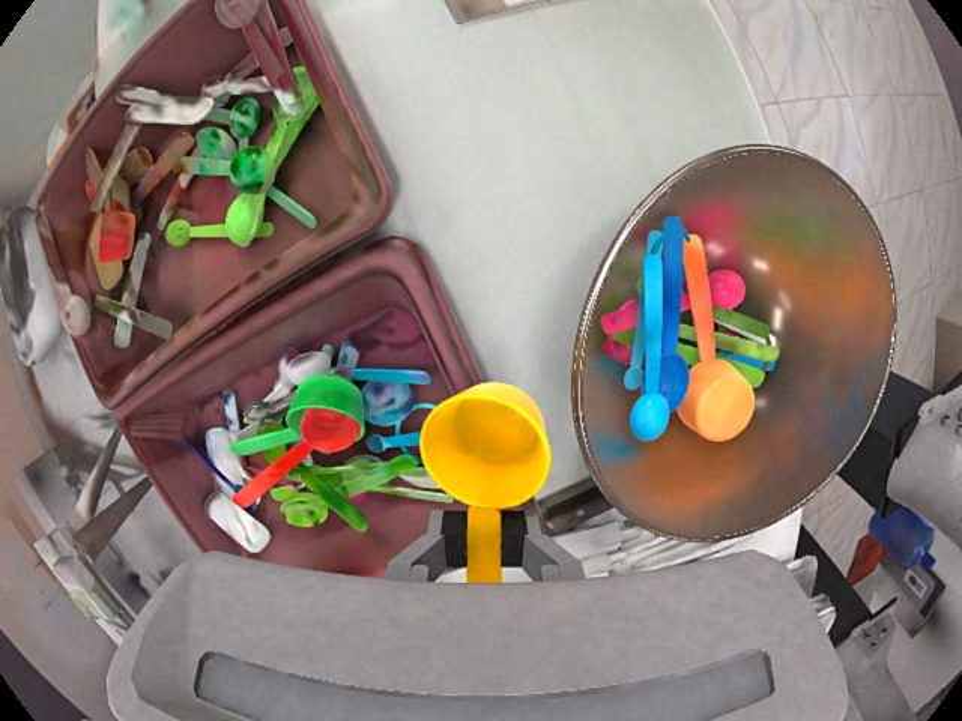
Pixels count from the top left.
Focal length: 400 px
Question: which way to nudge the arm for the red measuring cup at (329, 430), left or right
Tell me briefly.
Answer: Left, no doubt.

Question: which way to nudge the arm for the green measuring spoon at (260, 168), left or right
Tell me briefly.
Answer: Left, no doubt.

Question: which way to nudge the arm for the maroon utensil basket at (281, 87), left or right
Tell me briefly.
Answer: Left, no doubt.

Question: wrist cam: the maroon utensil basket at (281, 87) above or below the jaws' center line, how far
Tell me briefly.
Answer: Just 21.7 cm up.

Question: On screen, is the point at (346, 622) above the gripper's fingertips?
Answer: No.

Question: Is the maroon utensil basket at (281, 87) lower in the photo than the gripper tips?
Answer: No.

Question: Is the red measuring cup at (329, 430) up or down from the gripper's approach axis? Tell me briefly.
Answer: It's down.

